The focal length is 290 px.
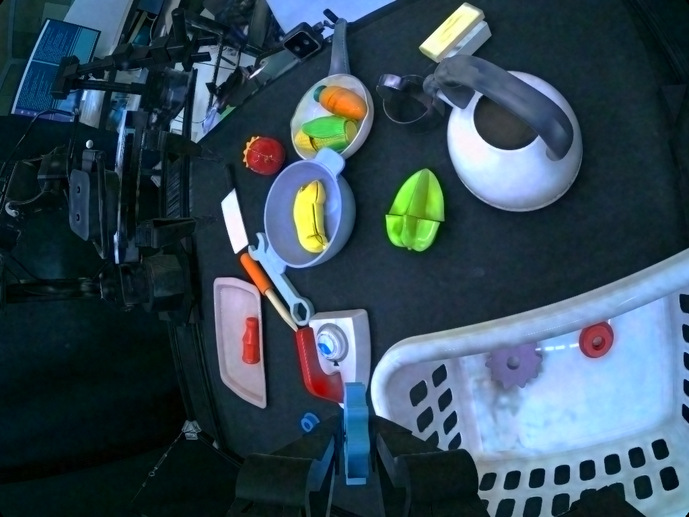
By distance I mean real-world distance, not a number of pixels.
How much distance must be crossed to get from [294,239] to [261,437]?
1.312ft

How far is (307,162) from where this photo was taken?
1.007 feet

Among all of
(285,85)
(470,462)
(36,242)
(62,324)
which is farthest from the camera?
(62,324)

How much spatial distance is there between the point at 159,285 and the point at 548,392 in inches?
25.71

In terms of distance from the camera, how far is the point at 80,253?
54.3 cm

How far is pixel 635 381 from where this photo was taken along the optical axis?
0.153 metres

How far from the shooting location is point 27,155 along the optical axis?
404 millimetres

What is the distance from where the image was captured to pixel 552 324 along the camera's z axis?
124 millimetres

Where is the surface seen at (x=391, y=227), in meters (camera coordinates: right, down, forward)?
(0.044, -0.029, 0.271)

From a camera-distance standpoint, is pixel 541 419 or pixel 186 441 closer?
pixel 541 419

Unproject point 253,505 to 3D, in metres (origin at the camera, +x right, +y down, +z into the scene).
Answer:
(-0.025, 0.066, 0.057)

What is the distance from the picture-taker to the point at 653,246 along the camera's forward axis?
5.97 inches

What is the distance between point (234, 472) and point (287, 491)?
0.661 meters

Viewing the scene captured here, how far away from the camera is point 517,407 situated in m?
0.223

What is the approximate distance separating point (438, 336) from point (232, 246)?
410 millimetres

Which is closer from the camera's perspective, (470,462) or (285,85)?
(470,462)

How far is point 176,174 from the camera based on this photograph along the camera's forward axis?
67.2cm

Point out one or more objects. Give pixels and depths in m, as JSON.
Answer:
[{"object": "white pot", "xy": [497, 116], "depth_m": 0.231}, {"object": "dark metallic round container", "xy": [391, 109], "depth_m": 0.282}, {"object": "green toy", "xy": [412, 231], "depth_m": 0.252}, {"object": "blue gear", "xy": [352, 449], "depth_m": 0.102}]
